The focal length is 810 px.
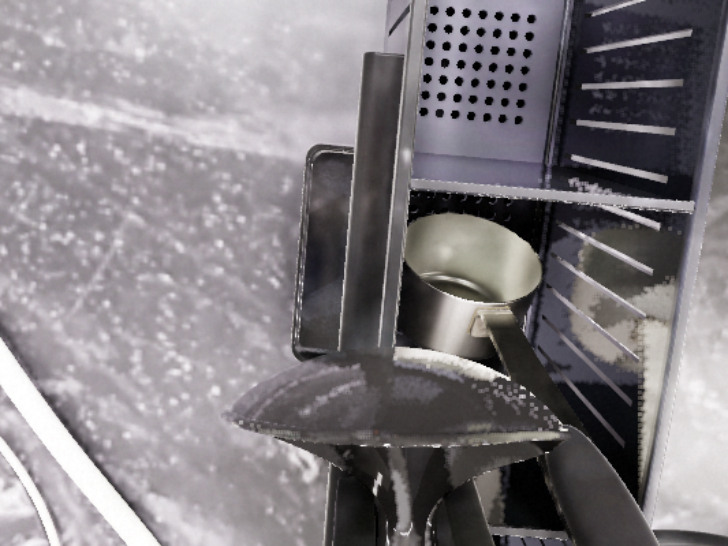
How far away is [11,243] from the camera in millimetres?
270

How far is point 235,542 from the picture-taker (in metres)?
0.294

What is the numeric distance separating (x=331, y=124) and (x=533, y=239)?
0.075 m

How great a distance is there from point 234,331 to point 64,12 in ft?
0.381

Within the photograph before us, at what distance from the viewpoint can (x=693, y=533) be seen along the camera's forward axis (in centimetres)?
27.3

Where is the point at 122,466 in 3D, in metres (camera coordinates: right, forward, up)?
(-0.086, 0.287, -0.069)

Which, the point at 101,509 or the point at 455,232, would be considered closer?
the point at 455,232

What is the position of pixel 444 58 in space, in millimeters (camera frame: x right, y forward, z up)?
(25, 247, 66)

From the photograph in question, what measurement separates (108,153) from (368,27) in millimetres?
94

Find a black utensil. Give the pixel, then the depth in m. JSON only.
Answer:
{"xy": [389, 434], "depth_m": 0.088}

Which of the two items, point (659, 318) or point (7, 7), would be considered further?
point (7, 7)

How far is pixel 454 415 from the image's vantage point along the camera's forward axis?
0.312 feet

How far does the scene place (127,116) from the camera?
0.261 meters

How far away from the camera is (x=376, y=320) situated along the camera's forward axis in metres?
0.178

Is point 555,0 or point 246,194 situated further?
point 246,194

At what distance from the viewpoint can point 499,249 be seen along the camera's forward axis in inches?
9.88

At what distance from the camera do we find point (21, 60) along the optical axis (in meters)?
0.257

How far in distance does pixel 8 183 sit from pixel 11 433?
89mm
